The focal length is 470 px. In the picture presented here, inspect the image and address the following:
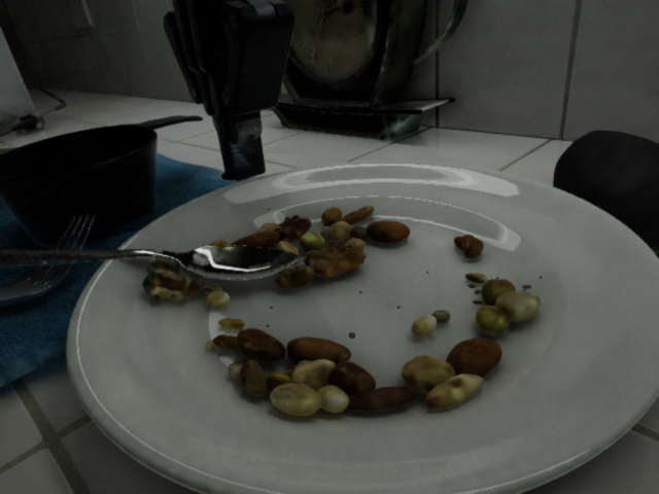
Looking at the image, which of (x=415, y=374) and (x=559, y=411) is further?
(x=415, y=374)

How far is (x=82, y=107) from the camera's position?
0.815 meters

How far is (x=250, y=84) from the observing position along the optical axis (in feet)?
0.764

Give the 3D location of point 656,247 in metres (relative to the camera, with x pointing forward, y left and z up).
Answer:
(0.199, -0.139, 0.000)

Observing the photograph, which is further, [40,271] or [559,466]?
[40,271]

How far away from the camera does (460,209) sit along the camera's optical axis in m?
0.229

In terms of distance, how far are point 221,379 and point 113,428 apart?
0.041 meters

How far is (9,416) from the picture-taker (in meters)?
0.155

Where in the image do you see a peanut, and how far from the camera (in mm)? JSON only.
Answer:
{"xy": [528, 305], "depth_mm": 156}

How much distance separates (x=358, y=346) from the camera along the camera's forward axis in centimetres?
16.1

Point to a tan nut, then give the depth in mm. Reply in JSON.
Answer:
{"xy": [423, 375], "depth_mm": 135}

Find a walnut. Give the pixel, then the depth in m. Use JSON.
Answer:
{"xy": [171, 281], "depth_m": 0.185}

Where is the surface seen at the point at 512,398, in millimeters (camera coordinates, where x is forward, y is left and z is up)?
(123, -48, -40)

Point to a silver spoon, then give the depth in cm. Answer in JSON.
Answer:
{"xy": [207, 265], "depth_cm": 20.4}

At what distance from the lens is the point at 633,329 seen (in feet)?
0.433

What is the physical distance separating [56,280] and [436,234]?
181mm

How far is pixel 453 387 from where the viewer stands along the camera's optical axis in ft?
0.422

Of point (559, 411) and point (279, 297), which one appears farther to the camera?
point (279, 297)

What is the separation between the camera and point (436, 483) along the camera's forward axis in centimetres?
9.6

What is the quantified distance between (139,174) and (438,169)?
0.169 metres

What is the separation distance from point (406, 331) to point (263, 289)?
2.57 inches

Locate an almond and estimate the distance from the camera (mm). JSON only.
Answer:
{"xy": [348, 382], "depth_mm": 137}
